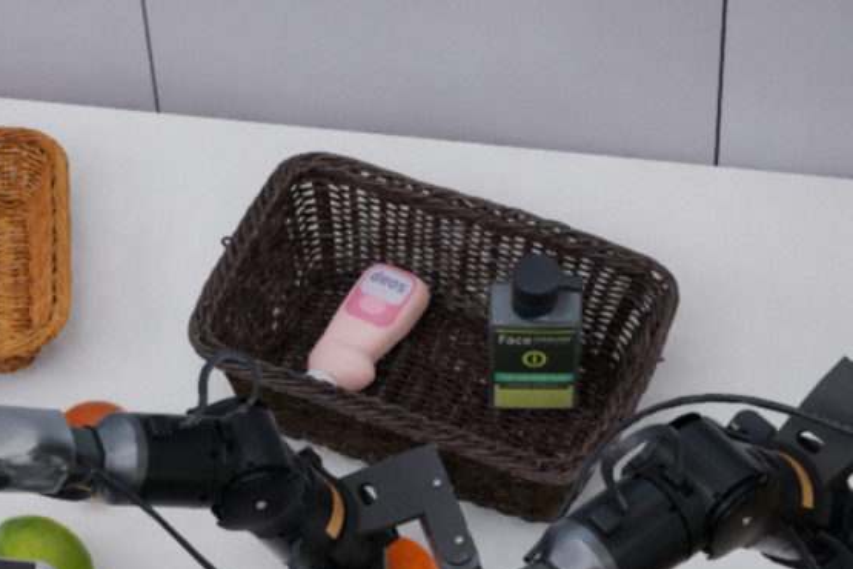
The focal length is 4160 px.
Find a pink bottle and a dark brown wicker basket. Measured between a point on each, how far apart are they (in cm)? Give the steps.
Pink bottle: pixel (343, 352), depth ≈ 281.2 cm
Dark brown wicker basket: pixel (386, 435), depth ≈ 275.3 cm
Offset across the image ≈ 6.1 cm
Depth offset = 281.2 − 275.3 = 5.9 cm
Straight-line distance = √(offset across the image² + depth offset²) = √(6.1² + 5.9²) = 8.5 cm
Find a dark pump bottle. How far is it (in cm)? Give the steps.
Position in the image: (526, 323)
Edge pixels: (489, 331), (580, 331)
Size in the image = 580 − 489 = 91 px
Real size ≈ 6.0 cm
Depth = focal length × real size / size in the image = 4160 × 6.0 / 91 = 274.3 cm
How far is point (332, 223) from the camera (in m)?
2.873
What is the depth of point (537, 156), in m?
2.962
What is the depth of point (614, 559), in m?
2.223
